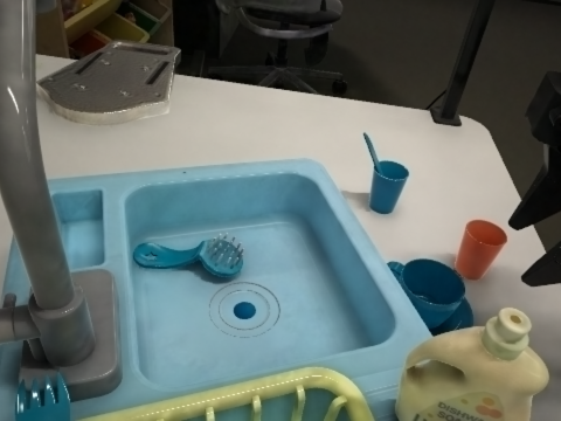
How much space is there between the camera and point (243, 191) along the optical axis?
45.3 centimetres

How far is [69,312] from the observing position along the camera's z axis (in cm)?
23.9

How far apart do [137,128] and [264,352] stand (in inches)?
16.95

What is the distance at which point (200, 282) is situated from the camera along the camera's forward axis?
41.7 centimetres

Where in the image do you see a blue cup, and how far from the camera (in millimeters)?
[389, 191], 556 millimeters

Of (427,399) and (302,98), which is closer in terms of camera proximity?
(427,399)

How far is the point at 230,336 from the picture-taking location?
0.376 meters

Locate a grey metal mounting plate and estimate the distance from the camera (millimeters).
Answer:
(142, 85), 743 millimeters

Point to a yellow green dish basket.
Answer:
(276, 384)

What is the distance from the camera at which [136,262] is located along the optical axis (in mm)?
420

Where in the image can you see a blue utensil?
[230,264]

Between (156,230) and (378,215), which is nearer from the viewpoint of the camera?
(156,230)

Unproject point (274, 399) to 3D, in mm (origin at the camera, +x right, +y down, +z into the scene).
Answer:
(-4, 110, 284)

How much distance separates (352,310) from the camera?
0.396 m

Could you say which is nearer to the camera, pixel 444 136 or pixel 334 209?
pixel 334 209

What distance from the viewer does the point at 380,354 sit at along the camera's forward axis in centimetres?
30.1

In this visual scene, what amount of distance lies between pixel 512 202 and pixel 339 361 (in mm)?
441

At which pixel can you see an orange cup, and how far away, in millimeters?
[482, 244], 473 millimeters

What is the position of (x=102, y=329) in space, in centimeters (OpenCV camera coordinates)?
(-10.2, 6.8, 28.1)

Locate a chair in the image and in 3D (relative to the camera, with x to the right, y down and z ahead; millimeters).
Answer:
(320, 12), at (167, -817, 2005)

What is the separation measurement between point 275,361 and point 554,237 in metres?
1.615

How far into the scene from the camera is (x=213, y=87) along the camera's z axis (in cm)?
81.3

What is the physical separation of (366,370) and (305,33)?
1.927m
